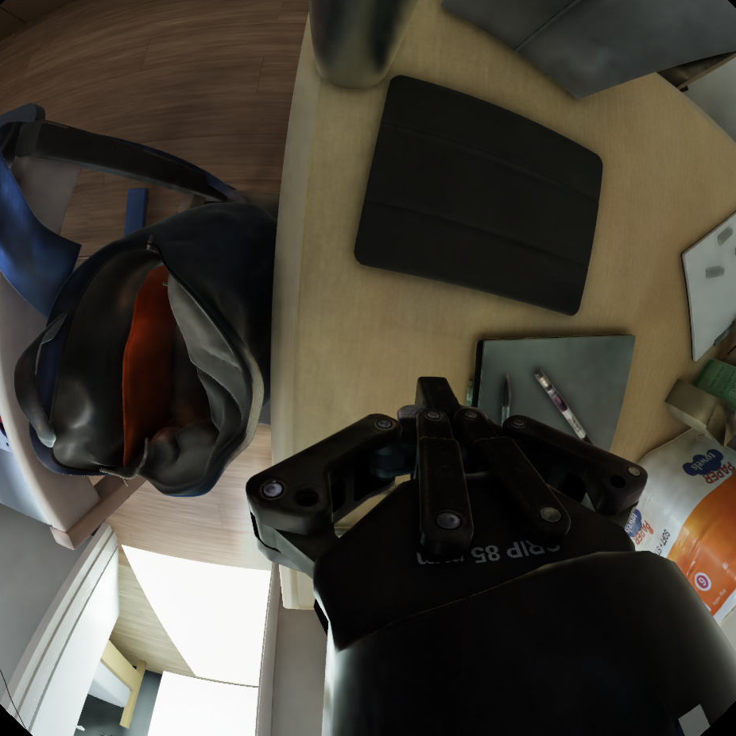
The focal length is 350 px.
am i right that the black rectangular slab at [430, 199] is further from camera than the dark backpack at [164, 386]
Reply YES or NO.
NO
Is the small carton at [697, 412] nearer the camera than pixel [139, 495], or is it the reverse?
The small carton at [697, 412]
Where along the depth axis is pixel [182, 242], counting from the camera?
27.5 centimeters
